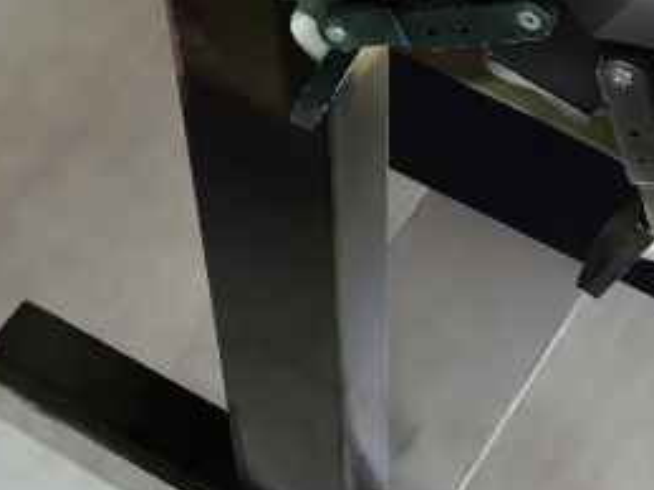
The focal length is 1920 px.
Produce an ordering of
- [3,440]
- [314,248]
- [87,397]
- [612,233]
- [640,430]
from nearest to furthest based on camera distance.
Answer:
[612,233], [3,440], [314,248], [87,397], [640,430]

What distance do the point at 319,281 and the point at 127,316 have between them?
60.7 cm

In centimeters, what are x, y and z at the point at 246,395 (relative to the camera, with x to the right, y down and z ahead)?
(-5.8, 10.7, 137.8)

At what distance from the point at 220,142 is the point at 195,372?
63.3 cm

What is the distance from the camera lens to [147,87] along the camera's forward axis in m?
1.897

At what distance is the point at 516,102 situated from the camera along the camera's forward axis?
2.856 feet

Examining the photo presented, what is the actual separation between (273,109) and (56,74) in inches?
35.33

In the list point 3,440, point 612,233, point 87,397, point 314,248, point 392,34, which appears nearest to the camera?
point 392,34

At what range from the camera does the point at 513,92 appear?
34.07 inches

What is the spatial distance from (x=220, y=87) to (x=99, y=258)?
0.748 metres

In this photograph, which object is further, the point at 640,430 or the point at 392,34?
the point at 640,430

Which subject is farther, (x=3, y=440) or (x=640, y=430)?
(x=640, y=430)

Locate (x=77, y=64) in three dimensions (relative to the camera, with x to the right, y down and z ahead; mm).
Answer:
(-245, -178, 1916)

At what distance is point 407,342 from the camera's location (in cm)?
160.2

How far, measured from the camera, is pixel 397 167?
1.676 metres

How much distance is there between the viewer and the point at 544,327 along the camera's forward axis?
1.603 meters

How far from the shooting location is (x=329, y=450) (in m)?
1.368

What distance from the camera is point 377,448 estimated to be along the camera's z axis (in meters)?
1.433

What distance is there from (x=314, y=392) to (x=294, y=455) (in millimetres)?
122

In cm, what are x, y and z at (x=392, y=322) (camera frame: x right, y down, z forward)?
(5.5, 6.5, 161.3)

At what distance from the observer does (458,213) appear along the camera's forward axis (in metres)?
1.667

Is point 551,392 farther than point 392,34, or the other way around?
point 551,392
